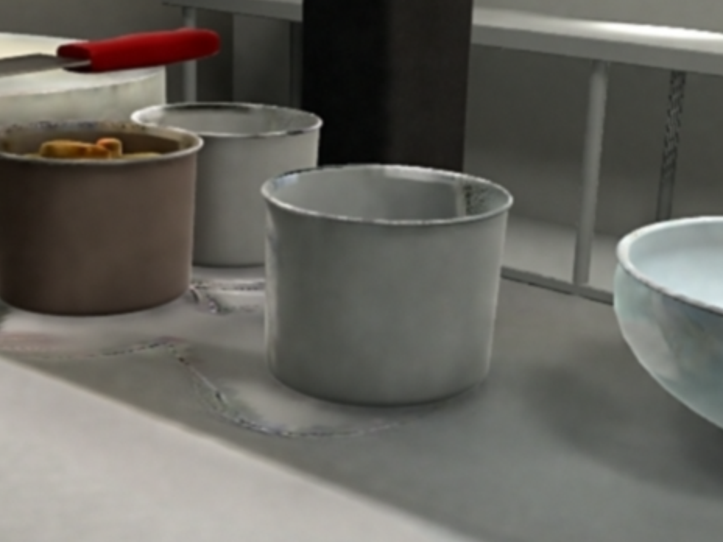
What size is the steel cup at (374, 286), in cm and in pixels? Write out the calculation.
Physical span ≈ 11.1 cm
Edge pixels: (265, 286), (498, 286)
Apparent span = 498 − 265 = 233 px
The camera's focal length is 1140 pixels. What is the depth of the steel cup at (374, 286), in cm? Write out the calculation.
Depth = focal length × physical span / apparent span = 1140 × 11.1 / 233 = 54.3 cm
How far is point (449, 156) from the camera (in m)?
1.268
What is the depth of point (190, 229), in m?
0.662
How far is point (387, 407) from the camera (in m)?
0.530
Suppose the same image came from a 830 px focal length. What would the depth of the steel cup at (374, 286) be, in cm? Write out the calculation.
Depth = focal length × physical span / apparent span = 830 × 11.1 / 233 = 39.5 cm
